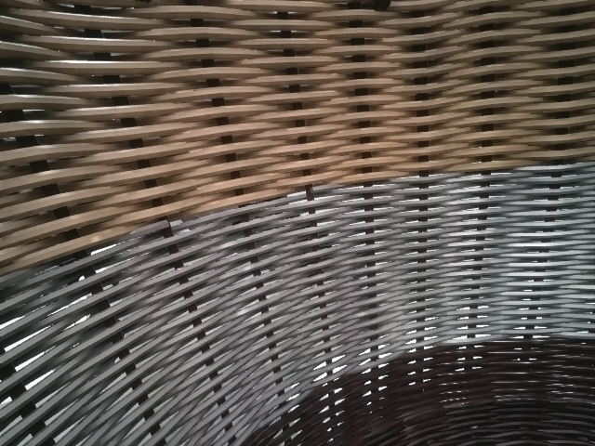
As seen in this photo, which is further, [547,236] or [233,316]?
[547,236]

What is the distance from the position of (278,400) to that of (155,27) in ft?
0.626

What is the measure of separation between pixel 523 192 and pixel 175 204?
0.206 metres

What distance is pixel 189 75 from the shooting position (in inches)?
6.61

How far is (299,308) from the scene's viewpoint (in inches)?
8.41

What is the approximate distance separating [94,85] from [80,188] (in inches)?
1.61

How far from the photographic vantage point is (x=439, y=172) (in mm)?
234

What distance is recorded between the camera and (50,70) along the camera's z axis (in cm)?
13.7

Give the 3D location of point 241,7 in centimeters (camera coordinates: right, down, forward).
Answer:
(-2.6, -10.1, 17.5)

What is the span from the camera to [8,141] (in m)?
0.129

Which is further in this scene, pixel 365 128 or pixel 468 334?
pixel 468 334

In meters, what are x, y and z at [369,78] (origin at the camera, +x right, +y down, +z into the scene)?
(0.041, -0.082, 0.214)

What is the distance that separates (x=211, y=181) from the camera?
0.597ft

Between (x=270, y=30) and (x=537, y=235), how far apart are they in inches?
7.90

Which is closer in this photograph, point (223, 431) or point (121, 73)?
point (121, 73)

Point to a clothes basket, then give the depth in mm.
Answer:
(76, 184), 145 mm

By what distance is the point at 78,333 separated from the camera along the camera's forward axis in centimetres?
14.0

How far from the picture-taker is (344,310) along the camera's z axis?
0.229 metres
